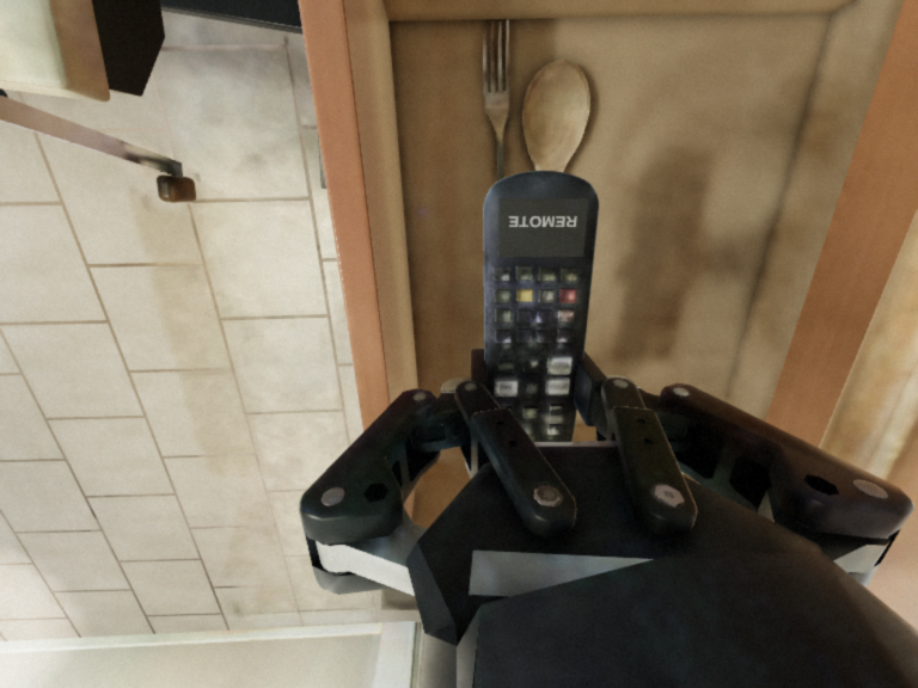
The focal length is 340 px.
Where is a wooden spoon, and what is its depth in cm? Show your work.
Pixel: (560, 110)
Endpoints: (522, 113), (587, 117)
Apparent size = √((587 − 522)² + (117 − 113)²) = 65 px
Physical size ≈ 5.3 cm
Depth = focal length × physical size ÷ apparent size = 340 × 5.3 ÷ 65 = 27.7 cm
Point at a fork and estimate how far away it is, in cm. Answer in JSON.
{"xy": [500, 116], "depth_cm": 27.9}
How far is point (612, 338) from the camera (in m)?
0.36
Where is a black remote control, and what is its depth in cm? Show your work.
Pixel: (540, 208)
Endpoints: (484, 306), (589, 306)
Apparent size = 589 − 484 = 105 px
Physical size ≈ 4.4 cm
Depth = focal length × physical size ÷ apparent size = 340 × 4.4 ÷ 105 = 14.2 cm
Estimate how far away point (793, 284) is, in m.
0.31
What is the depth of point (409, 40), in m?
0.26
